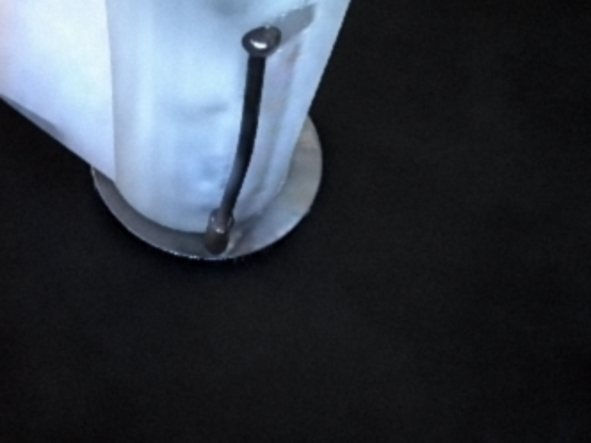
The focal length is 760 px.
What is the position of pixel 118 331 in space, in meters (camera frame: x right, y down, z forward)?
(-0.115, 0.072, 0.496)

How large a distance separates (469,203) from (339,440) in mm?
208

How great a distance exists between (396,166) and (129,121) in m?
0.236

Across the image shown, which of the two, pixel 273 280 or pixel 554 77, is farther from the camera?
pixel 554 77

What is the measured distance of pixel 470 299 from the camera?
21.79 inches

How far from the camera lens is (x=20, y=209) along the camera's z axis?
0.518 m

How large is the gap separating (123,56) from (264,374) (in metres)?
0.230

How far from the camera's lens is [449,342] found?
537 millimetres

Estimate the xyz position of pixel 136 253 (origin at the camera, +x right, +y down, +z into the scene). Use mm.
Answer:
(-109, 22, 520)

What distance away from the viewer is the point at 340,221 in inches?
22.05

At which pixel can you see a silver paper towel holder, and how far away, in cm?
(259, 242), 52.4 cm

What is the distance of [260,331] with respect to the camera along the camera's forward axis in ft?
1.687

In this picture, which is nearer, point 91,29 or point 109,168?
point 91,29

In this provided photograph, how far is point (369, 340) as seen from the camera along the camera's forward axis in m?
0.526

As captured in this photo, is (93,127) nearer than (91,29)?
No

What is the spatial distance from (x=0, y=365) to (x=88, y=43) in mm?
211

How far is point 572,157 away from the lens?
624mm

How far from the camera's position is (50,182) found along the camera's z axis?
0.530 m
